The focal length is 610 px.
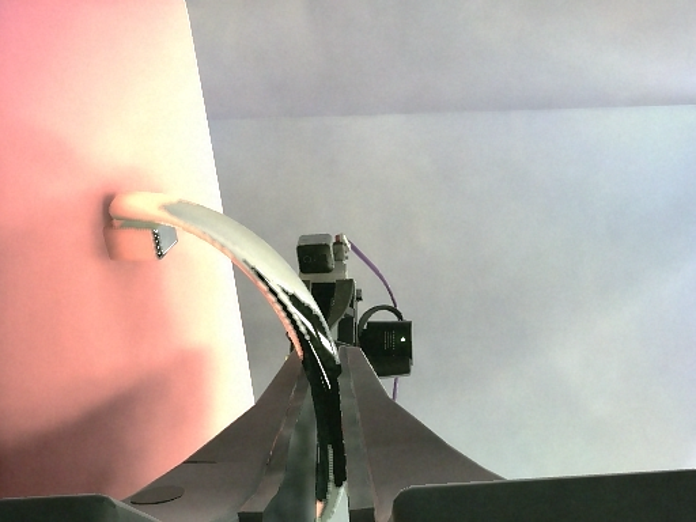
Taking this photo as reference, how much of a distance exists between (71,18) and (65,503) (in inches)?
3.83

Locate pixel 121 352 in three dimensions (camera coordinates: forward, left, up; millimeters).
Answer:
(121, 44, -18)

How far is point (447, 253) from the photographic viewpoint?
1009 mm

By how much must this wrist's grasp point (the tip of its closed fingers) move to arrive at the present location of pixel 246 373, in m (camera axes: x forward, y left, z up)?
(0.060, 0.028, -0.019)

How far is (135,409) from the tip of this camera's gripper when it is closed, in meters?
0.043

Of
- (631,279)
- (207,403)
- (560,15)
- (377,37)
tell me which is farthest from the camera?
(631,279)

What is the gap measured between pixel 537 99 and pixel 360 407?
0.951m

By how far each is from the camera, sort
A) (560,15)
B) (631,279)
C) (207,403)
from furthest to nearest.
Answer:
(631,279) → (560,15) → (207,403)

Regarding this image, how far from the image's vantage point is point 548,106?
0.983 meters

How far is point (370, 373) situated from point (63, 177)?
0.065m

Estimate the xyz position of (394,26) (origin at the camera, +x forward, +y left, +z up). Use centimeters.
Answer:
(73.6, -5.6, 28.1)

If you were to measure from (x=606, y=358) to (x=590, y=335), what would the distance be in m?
0.044

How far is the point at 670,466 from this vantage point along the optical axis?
95.4 centimetres

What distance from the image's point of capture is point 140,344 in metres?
0.128

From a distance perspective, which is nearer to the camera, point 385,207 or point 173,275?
point 173,275

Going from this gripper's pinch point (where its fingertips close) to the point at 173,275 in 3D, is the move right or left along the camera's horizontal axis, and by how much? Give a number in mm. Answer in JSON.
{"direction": "left", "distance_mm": 36}

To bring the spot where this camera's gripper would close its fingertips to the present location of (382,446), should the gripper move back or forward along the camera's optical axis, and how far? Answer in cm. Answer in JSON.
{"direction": "back", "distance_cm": 5.6}

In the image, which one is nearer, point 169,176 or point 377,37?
point 169,176

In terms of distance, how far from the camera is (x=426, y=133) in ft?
3.348

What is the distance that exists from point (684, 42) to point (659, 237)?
31.5cm

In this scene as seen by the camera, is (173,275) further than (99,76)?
Yes

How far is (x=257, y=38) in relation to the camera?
772 millimetres

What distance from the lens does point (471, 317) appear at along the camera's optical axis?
1.000m

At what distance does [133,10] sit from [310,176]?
3.031 ft

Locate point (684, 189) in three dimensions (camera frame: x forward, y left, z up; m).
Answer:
(0.962, -0.527, 0.112)

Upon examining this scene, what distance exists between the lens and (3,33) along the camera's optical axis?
3.52 inches

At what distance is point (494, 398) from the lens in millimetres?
991
